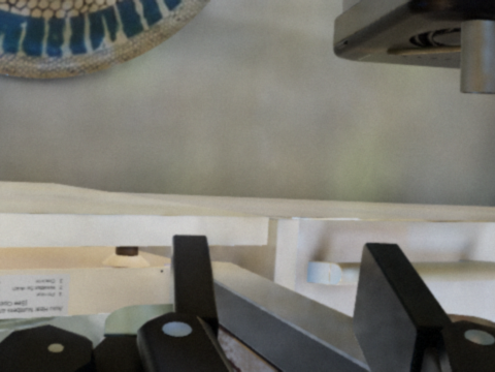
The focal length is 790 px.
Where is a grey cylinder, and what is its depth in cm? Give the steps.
Position in the image: (474, 76)
Endpoints: (479, 94), (481, 19)
Size in pixels = √((481 − 479)² + (94 − 19)²) = 75 px
Real size ≈ 5.2 cm
Depth = focal length × real size / size in pixels = 790 × 5.2 / 75 = 54.8 cm
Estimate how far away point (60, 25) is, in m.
0.823
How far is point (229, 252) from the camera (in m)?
0.587
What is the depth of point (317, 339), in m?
0.301
